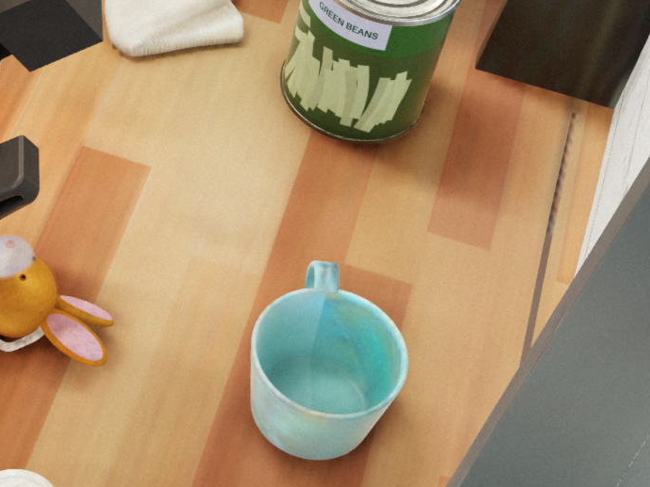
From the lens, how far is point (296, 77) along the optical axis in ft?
2.410

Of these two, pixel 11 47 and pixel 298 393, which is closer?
pixel 11 47

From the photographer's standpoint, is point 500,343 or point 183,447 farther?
point 500,343

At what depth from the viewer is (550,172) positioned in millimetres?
755

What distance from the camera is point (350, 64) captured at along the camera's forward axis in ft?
2.318

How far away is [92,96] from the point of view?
2.393ft

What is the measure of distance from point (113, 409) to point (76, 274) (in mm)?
65

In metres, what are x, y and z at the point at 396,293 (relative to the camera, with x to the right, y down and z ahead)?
(0.029, 0.021, 0.693)

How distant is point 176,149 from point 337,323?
0.123m

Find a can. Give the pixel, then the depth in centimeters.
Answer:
(368, 77), 71.0 centimeters

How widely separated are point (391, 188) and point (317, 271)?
104 mm

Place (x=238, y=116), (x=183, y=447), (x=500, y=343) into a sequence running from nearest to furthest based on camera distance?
1. (x=183, y=447)
2. (x=500, y=343)
3. (x=238, y=116)

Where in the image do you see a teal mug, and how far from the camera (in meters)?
[332, 400], 0.650 meters

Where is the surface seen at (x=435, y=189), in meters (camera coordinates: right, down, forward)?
(0.048, -0.024, 0.734)

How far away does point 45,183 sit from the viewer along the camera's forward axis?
0.694 m

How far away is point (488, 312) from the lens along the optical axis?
69.6 cm

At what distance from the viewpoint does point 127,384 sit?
0.640 m

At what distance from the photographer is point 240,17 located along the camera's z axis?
0.769m

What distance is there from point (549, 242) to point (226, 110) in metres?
0.153
